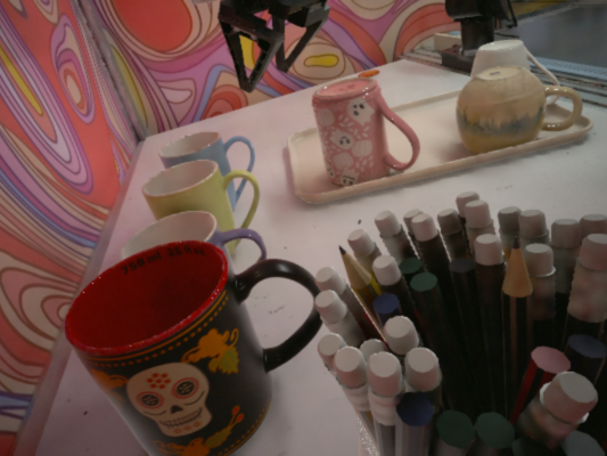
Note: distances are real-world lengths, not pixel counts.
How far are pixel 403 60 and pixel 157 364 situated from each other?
3.483 ft

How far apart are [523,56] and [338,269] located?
15.76 inches

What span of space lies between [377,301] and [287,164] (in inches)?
22.71

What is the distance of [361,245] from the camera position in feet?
0.408

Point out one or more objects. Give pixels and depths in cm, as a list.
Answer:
- light green mug [172, 186]: 47.5 cm
- large black mug [182, 323]: 22.0 cm
- pink mug [359, 104]: 49.6 cm
- pencil [562, 395]: 7.1 cm
- beige rounded mug [506, 107]: 49.6 cm

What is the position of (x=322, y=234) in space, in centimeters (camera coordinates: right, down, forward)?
(2.1, 0.7, 47.7)

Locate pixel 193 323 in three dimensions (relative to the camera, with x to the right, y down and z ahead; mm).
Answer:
(-59, 51, 224)

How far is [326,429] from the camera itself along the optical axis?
0.276 m

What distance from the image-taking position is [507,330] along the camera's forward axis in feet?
0.366

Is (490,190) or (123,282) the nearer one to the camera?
(123,282)

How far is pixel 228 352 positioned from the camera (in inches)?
9.74

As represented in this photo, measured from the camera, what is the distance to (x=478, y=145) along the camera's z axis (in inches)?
21.13

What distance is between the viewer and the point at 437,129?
2.131ft

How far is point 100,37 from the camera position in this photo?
966 millimetres

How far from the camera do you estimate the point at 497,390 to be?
127 millimetres

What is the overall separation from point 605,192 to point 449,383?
1.306 feet

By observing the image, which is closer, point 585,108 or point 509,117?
point 509,117

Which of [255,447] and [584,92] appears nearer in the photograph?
[255,447]
